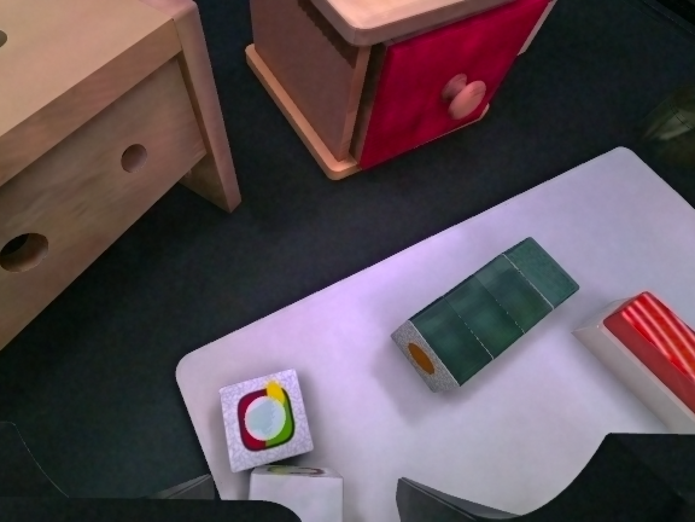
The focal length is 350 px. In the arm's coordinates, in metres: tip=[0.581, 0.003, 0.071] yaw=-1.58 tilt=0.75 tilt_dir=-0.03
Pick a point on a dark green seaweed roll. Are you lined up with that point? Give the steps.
Dark green seaweed roll: pixel (553, 283)
Where the gripper would land if lowered vertically: (304, 475)
Gap right in the picture ≈ 0.124 m
Gap up in the picture ≈ 0.091 m
Picture right, in the arm's axes = (cos(yaw), sin(yaw)) = (cos(-1.58), sin(-1.58)) = (-0.009, -1.000)
Picture up, in the arm's axes = (-sin(yaw), cos(yaw)) = (1.000, -0.009)
Move = gap right · picture right + gap up · picture up = 0.124 · (-0.009, -1.000) + 0.091 · (1.000, -0.009) = (0.090, -0.125) m
New position = tip + move = (0.581, 0.003) + (0.090, -0.125) = (0.671, -0.122) m
Distance to move = √(0.090² + (-0.125)²) = 0.154 m
Lined up (within 0.02 m)? 0.154 ≥ 0.02, so no
